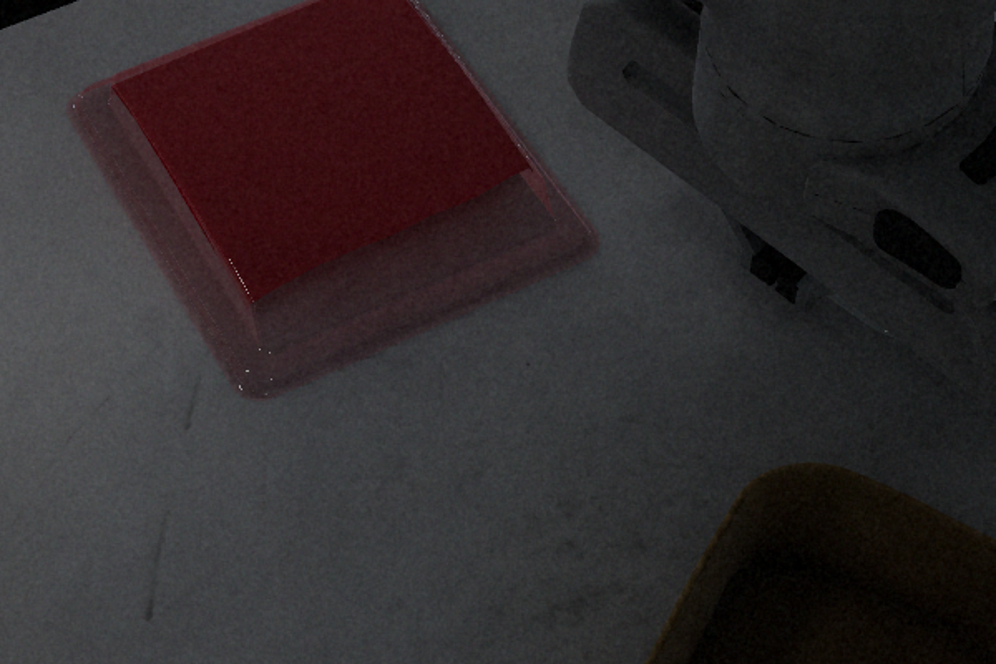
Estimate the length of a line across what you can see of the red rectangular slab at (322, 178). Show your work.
Physical span ≈ 15.1 cm
Endpoints: (151, 255), (497, 101)
Apparent span = √((497 − 151)² + (255 − 101)²) = 379 px
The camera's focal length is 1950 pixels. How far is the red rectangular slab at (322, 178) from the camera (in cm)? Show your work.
Depth = focal length × physical span ÷ apparent span = 1950 × 15.1 ÷ 379 = 77.7 cm
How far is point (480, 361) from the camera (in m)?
0.740
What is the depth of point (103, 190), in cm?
78.2
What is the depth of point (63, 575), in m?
0.685
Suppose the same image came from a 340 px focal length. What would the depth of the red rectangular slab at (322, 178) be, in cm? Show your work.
Depth = focal length × physical span ÷ apparent span = 340 × 15.1 ÷ 379 = 13.5 cm
